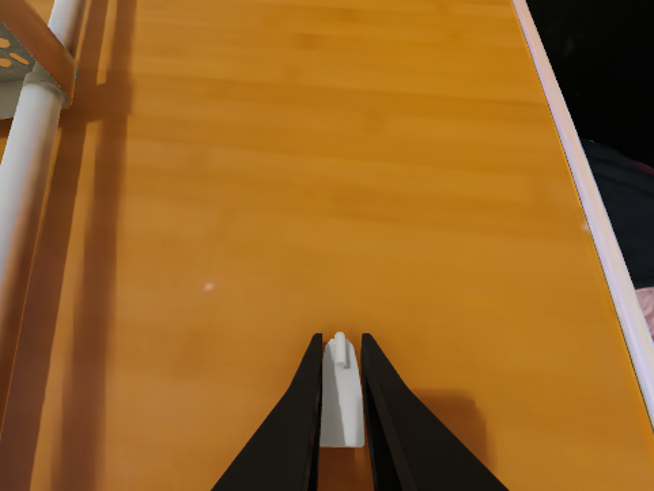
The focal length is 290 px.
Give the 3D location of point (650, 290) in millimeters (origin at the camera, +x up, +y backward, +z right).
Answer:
(-98, -660, 734)

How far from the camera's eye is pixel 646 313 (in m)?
0.637

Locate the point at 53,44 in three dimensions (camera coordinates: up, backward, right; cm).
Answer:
(12.0, -16.5, -16.2)

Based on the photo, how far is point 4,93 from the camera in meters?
0.179

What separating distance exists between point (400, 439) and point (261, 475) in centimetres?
2.8

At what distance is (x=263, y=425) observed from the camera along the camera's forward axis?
6.7 centimetres

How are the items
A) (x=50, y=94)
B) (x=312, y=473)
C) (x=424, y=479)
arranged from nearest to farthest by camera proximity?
(x=424, y=479) → (x=312, y=473) → (x=50, y=94)

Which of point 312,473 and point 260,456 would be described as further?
point 312,473

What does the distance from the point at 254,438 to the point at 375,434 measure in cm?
4.8

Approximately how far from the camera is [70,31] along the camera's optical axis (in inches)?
7.39

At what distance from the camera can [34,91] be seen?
155 mm

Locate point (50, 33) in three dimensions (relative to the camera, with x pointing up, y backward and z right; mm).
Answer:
(127, -165, -164)

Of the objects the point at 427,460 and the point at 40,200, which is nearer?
the point at 427,460

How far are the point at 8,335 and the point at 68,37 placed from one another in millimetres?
194

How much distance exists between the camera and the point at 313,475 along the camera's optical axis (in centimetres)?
8.9

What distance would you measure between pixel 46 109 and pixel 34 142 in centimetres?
2.6

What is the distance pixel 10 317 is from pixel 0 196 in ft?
0.182

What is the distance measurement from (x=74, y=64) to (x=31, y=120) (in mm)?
62

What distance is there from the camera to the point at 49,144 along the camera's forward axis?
15.3 cm

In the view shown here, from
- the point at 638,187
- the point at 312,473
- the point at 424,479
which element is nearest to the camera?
the point at 424,479

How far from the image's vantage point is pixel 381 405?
0.260ft

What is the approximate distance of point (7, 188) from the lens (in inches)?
5.13

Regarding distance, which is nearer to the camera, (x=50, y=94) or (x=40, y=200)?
(x=40, y=200)
